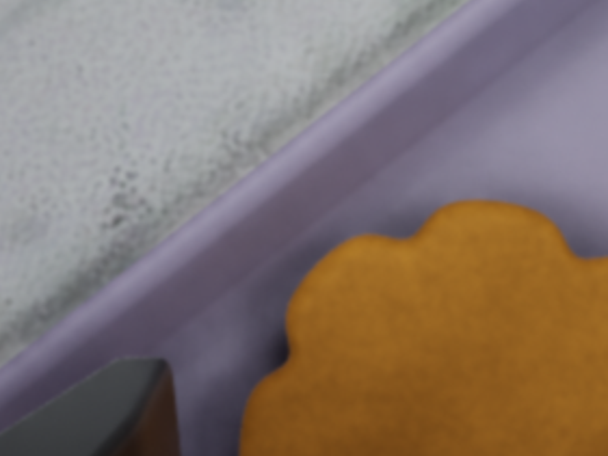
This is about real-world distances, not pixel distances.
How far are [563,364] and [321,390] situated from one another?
2.0 centimetres

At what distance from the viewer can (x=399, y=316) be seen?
115 millimetres

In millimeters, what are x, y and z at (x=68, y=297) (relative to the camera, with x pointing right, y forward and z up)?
(-22, 135, -7)

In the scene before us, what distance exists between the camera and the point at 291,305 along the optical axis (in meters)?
0.117

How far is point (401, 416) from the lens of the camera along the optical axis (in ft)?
0.377

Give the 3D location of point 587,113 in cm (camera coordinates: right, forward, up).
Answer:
(2.6, 12.9, 1.1)

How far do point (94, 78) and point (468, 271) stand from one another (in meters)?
0.043

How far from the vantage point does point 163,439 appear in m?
0.103

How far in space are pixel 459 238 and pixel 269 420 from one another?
0.022 m

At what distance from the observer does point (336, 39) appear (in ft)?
0.441

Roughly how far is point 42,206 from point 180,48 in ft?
0.066

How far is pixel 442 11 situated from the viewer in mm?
134

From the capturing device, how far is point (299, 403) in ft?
0.379

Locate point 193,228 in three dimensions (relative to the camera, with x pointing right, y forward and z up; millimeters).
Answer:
(-9, 121, 0)

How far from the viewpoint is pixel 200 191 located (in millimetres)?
134

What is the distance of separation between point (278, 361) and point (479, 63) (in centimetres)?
3.3

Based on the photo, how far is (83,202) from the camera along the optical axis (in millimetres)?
135
